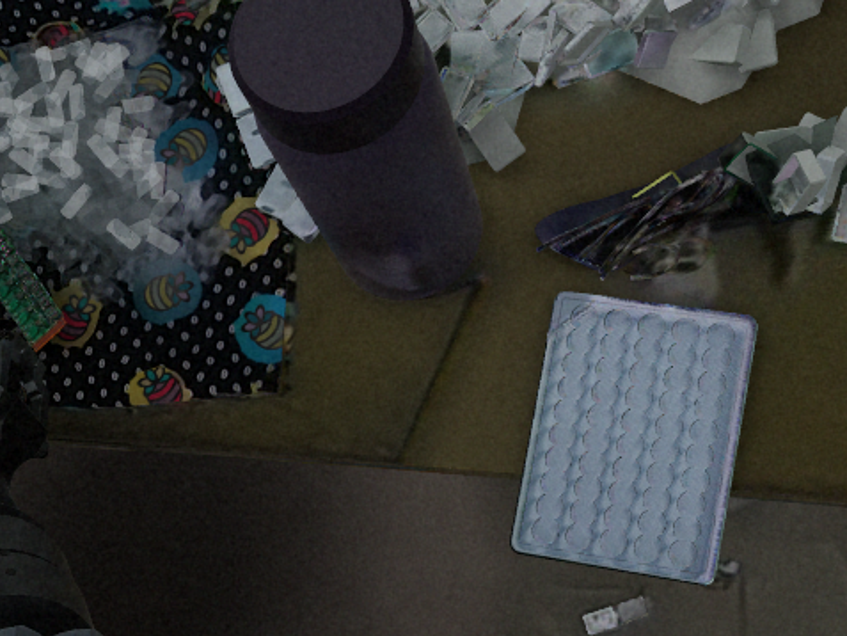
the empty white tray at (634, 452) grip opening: 9.4 centimeters
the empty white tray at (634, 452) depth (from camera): 81.8 centimeters
